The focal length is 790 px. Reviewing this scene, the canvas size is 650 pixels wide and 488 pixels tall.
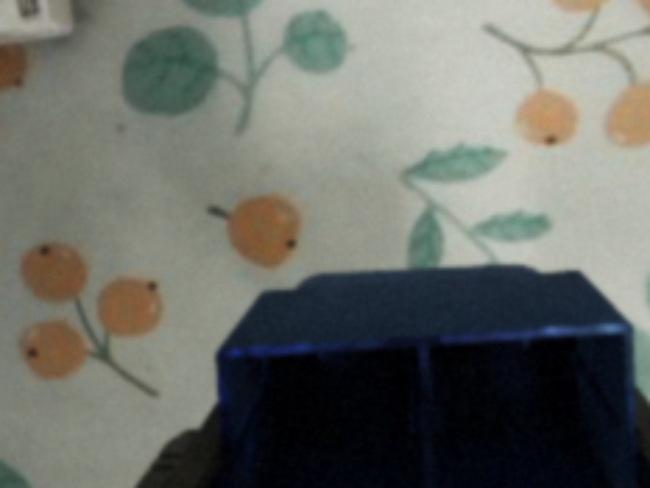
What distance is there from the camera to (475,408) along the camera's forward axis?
152mm

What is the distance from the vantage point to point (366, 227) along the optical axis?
0.27m

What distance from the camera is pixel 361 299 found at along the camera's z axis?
0.460 ft

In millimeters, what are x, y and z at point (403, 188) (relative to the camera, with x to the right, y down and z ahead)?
(27, -19, 262)

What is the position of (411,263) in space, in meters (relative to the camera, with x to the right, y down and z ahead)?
(0.030, 0.006, 0.267)

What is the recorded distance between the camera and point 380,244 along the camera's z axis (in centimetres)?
26.7

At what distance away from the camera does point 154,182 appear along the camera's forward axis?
272 mm

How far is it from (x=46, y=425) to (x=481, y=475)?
198 millimetres

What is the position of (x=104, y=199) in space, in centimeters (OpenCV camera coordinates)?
(-7.3, -1.6, 27.5)

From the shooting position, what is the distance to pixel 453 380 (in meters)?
0.15

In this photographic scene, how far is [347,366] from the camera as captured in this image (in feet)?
0.50

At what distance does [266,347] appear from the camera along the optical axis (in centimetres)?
11.9

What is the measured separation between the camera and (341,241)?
268mm
